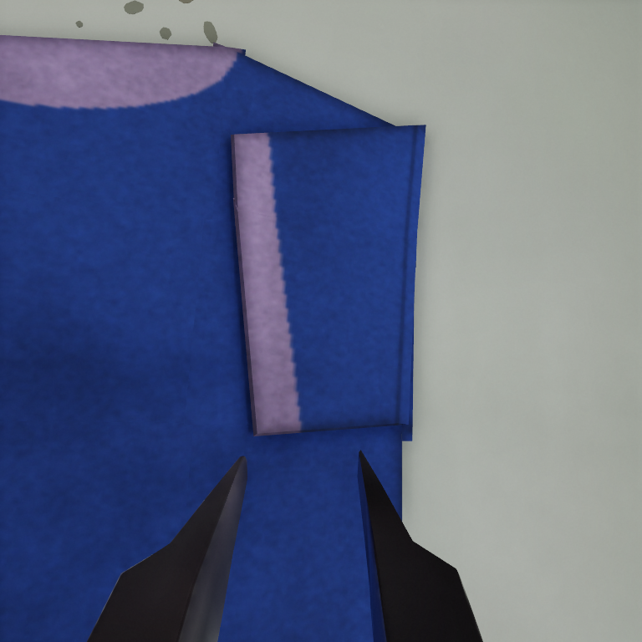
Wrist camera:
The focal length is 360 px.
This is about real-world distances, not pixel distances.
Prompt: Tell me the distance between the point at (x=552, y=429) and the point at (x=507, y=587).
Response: About 68 mm.

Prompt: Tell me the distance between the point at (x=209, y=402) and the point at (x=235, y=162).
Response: About 88 mm.

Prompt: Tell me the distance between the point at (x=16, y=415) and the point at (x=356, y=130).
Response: About 157 mm.

